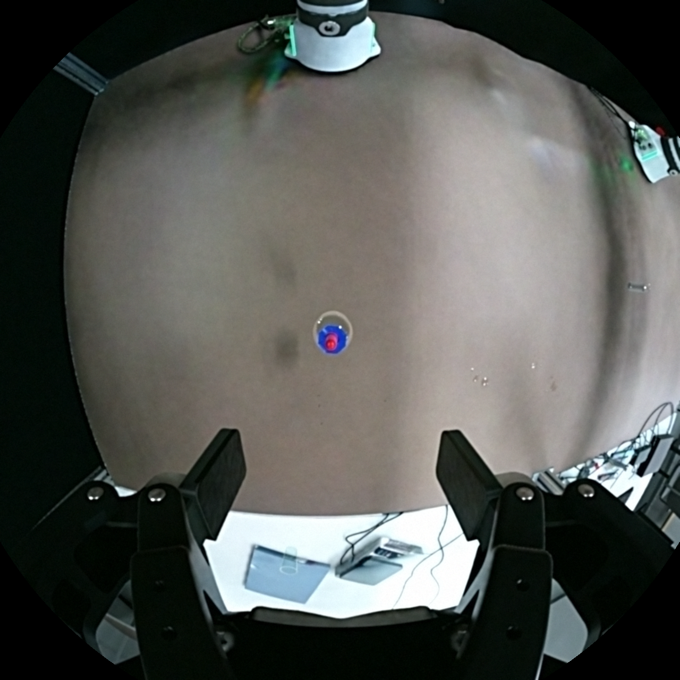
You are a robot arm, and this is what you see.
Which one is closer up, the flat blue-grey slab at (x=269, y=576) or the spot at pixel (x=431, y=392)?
The spot at pixel (x=431, y=392).

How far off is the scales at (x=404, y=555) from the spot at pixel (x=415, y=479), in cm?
25.4 cm.

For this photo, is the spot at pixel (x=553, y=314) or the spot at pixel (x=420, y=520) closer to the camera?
The spot at pixel (x=553, y=314).

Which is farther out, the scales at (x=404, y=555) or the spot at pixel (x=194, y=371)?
The scales at (x=404, y=555).

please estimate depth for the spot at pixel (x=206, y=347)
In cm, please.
44.9 cm.

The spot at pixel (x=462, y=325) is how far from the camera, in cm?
45.0 cm.

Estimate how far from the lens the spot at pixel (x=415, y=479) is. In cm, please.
51.4 cm.

